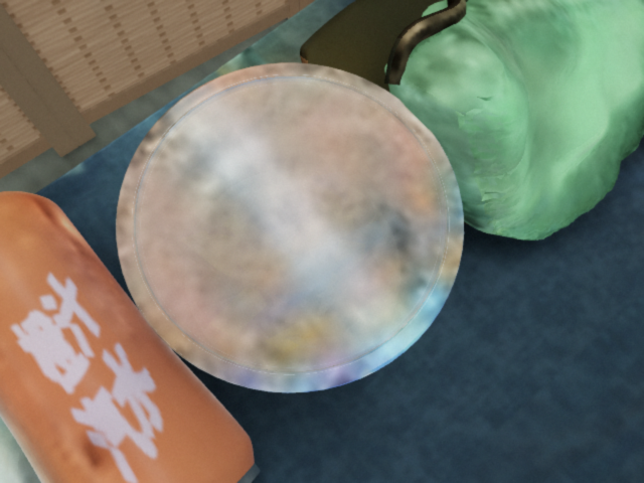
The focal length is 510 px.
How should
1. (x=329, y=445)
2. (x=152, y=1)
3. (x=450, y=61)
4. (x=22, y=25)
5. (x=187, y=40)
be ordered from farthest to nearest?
(x=187, y=40)
(x=152, y=1)
(x=22, y=25)
(x=329, y=445)
(x=450, y=61)

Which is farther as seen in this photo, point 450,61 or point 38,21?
point 38,21

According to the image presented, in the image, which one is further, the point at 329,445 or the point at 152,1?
the point at 152,1

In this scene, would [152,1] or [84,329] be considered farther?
[152,1]

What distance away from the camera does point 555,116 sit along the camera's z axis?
0.614 ft

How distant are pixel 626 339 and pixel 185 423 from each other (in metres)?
0.179

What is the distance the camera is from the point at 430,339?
0.210m

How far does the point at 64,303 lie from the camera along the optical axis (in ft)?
0.515

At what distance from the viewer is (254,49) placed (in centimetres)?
24.4

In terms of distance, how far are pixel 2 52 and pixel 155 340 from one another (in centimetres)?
75.8

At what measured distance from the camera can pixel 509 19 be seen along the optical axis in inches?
7.20

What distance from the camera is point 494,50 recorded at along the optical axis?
6.04 inches

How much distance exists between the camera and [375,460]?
0.196 m

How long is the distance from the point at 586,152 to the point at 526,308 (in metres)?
0.067

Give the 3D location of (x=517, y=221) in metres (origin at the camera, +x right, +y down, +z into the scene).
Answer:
(0.073, -0.007, 0.193)

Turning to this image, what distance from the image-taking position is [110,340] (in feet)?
0.515

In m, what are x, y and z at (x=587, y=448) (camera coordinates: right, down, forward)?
(0.104, 0.081, 0.201)

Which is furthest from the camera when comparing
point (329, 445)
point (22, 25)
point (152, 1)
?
point (152, 1)

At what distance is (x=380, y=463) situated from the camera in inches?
7.71

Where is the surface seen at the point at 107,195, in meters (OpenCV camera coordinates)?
(-0.092, -0.020, 0.220)

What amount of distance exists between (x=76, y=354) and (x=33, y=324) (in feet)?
0.052

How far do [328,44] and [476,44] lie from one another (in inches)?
3.20

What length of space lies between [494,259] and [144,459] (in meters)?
0.156
